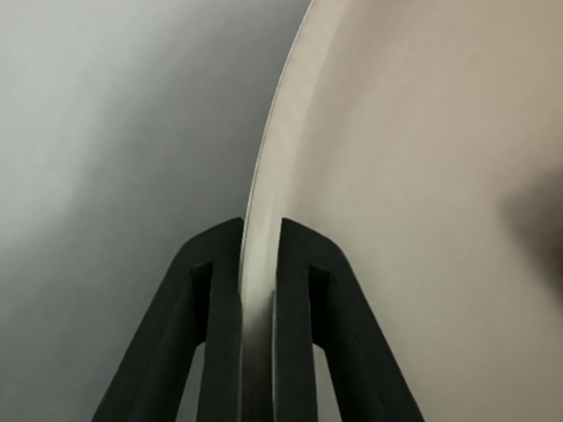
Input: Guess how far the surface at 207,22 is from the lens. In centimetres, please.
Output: 17 cm
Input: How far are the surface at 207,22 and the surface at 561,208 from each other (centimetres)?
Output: 9 cm
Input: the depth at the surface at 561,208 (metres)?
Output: 0.12 m
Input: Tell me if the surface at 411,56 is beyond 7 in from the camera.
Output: no
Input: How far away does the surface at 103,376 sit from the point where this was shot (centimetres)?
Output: 14 cm
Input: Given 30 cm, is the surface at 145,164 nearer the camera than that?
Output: yes
